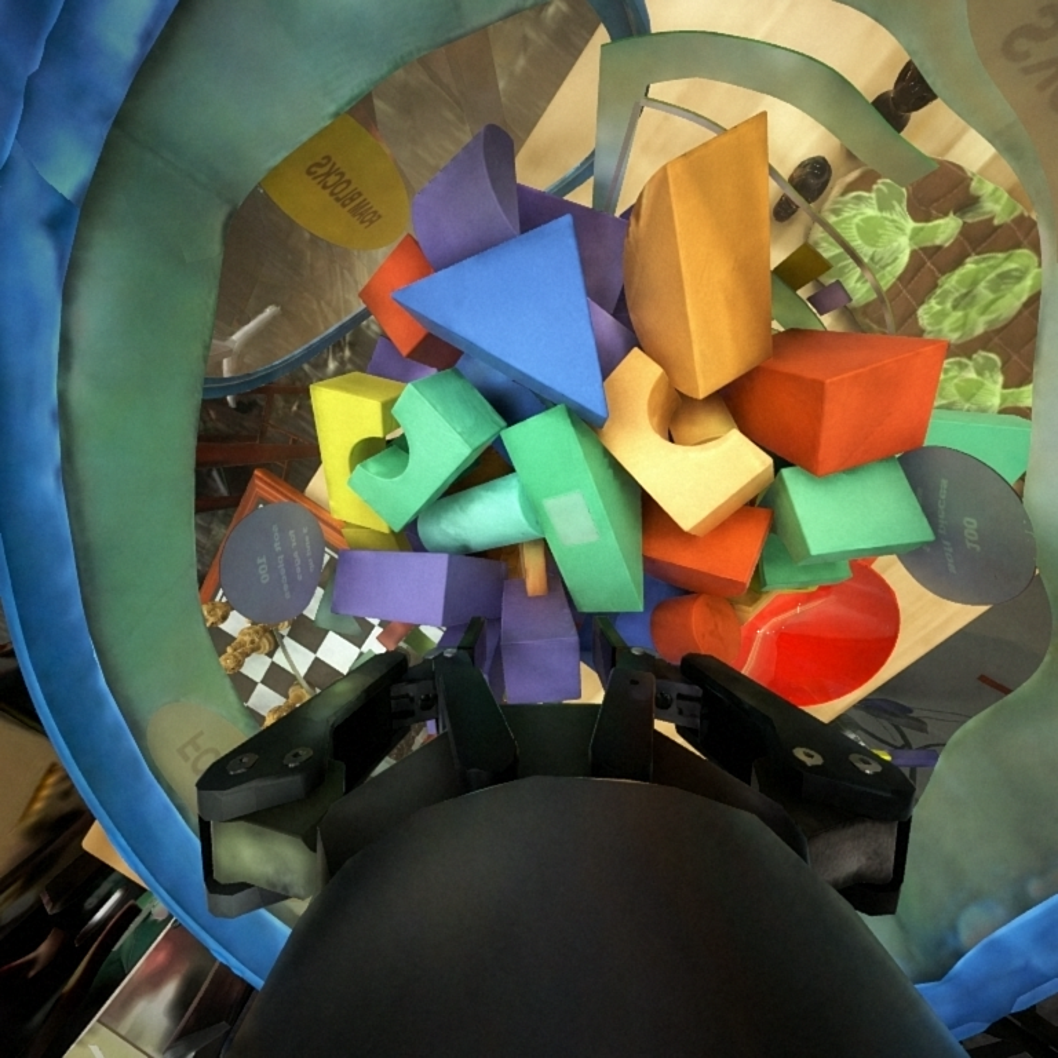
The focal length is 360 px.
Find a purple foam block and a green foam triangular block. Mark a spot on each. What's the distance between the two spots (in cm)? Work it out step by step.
Purple foam block: at (540, 639), depth ≈ 17.2 cm
Green foam triangular block: at (561, 475), depth ≈ 16.1 cm
Gap in the image plane ≈ 7.7 cm
Depth gap = 17.2 - 16.1 = 1.1 cm
Total distance = √(gap in the image plane² + depth gap²) = √(7.7² + 1.1²) = 7.8 cm
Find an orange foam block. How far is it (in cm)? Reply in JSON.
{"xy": [678, 230], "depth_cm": 11.4}
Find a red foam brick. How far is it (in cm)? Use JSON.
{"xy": [874, 404], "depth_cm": 12.0}
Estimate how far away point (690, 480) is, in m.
0.14
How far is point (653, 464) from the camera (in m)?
0.15
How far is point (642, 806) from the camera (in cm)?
3.6
